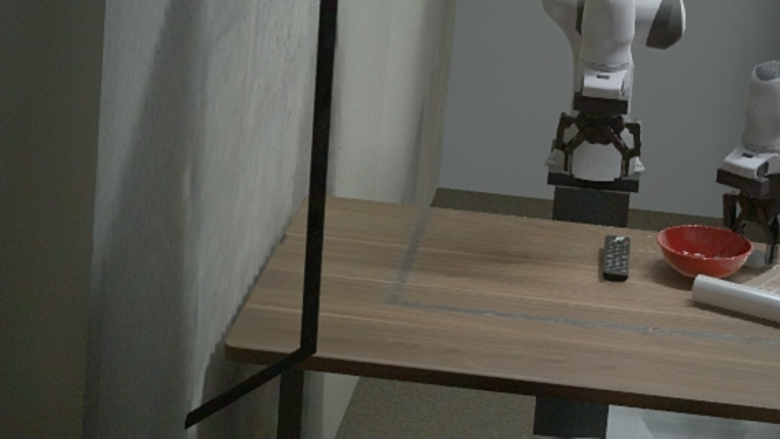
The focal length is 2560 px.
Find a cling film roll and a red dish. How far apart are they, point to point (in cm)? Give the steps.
Cling film roll: pixel (712, 295), depth ~ 420.5 cm
Red dish: pixel (695, 258), depth ~ 427.8 cm
Offset in the image plane ~ 6.2 cm
Depth offset = 427.8 - 420.5 = 7.3 cm
Total distance = sqrt(offset in the image plane**2 + depth offset**2) = sqrt(6.2**2 + 7.3**2) = 9.6 cm
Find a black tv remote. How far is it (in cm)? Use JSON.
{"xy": [618, 258], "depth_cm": 434.7}
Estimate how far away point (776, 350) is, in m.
4.065
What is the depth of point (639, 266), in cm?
437.5
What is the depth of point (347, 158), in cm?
524.1
